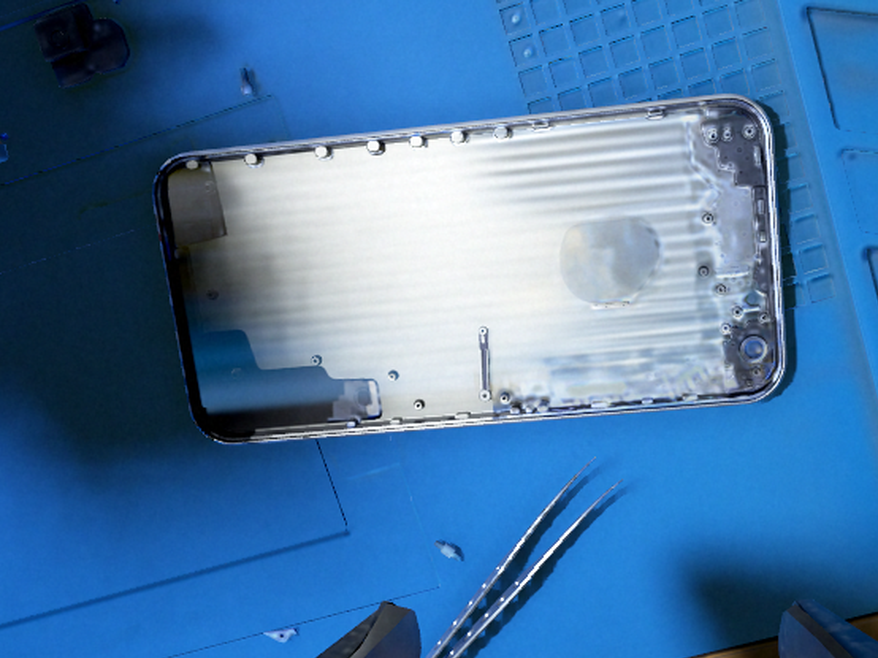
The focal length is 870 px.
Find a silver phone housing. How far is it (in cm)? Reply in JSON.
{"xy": [406, 227], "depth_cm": 22.5}
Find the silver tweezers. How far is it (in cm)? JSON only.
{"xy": [474, 633], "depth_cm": 23.5}
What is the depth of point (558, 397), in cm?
23.0
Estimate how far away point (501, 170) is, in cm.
22.1
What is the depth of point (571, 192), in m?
0.221
